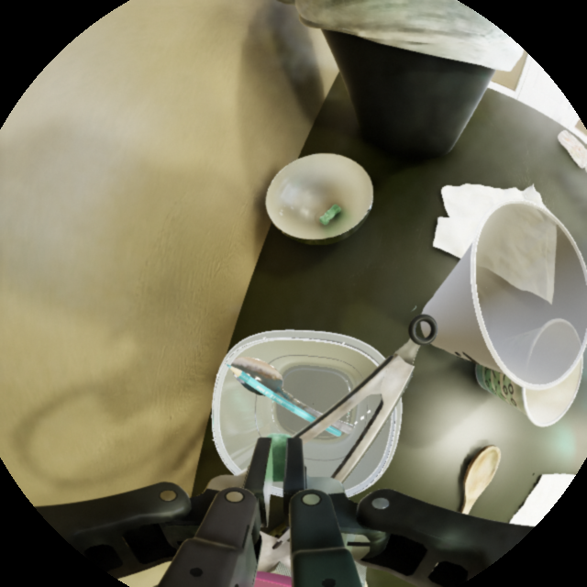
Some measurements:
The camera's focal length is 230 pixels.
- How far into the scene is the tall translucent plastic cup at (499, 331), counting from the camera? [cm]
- I'd estimate 14.5 cm.
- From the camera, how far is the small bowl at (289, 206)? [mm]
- It's roughly 288 mm from the lens.
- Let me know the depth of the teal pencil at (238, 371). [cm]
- Around 19.2 cm.
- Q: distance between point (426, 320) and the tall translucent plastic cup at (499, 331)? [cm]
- Just about 8.5 cm.
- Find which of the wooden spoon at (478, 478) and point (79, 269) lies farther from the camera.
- The wooden spoon at (478, 478) is more distant.
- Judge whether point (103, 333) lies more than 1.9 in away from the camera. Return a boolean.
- True
